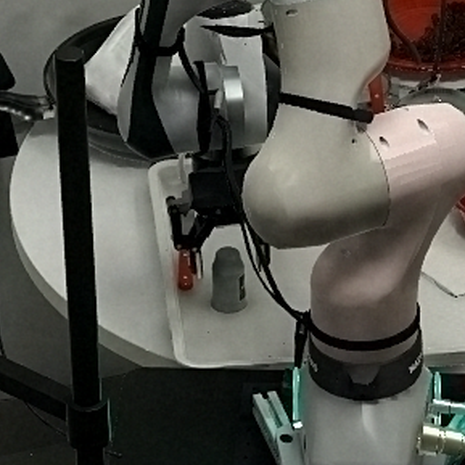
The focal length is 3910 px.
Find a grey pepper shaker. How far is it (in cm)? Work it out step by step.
Pixel: (224, 288)
Edges: (229, 246), (229, 313)
Apparent size = 313 - 246 = 67 px
Real size ≈ 7.9 cm
Depth = focal length * real size / apparent size = 3910 * 7.9 / 67 = 461.0 cm
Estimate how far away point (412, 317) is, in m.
4.004
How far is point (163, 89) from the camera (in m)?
4.211
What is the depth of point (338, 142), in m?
3.864
